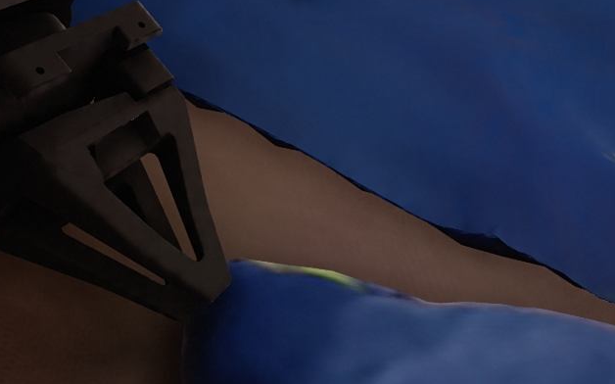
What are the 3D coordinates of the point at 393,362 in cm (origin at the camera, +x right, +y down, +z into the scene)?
(3.1, 6.3, 23.8)

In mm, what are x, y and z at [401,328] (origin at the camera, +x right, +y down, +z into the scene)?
(36, 53, 249)

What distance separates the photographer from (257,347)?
23.9 cm

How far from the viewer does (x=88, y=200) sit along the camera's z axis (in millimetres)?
214

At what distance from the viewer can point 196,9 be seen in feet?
1.246

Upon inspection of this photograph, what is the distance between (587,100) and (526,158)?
8.0 cm

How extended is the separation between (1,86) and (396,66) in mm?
236

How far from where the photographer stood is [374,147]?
0.340m

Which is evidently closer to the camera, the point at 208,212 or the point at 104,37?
the point at 104,37

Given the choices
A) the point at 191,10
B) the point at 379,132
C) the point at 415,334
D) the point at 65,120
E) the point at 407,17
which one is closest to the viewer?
the point at 65,120

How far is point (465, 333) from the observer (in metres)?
0.252

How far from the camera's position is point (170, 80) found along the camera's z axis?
9.79 inches

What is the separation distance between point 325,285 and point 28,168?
12.1cm

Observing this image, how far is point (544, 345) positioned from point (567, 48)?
0.232m

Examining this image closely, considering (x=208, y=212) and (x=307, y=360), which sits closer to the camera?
(x=307, y=360)

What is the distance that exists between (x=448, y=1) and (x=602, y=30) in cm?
10.5

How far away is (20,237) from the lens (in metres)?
0.239

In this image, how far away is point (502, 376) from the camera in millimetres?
243

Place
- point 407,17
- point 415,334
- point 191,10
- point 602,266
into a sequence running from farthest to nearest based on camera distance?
point 407,17
point 191,10
point 602,266
point 415,334

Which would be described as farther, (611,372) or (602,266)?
(602,266)

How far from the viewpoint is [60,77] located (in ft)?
0.664

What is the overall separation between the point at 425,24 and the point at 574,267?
7.03 inches

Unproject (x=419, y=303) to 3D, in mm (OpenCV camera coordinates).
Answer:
(48, 47, 276)
